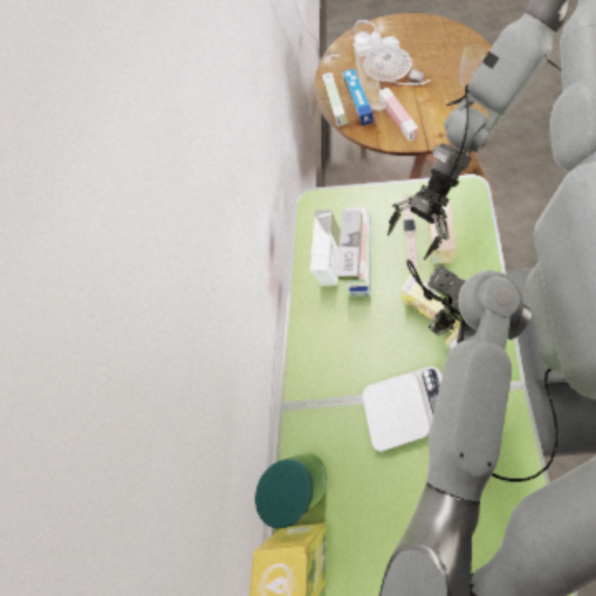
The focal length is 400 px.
Operator: What's the camera depth reading for the yellow box seen at 302,548?
Robot: I'd say 846mm.
Operator: Depth of the surface at 490,376 from the viewer?
Robot: Maybe 515mm.
Operator: If I'm looking through this camera, how far away is the surface at 475,353?
Robot: Its depth is about 521mm.
Operator: Give me the direct distance from the green canister seen at 272,502 to the yellow box seen at 302,548.
Robot: I get 91mm.
Operator: From this vantage point, how far off is the green canister seen at 272,502?
Robot: Roughly 887mm.
Operator: Where along the depth axis is the surface at 482,404, counting from the camera?
Robot: Around 511mm.
Operator: Is the gap between the camera and the surface at 449,389 smaller than 930mm? True or false?
Robot: True.
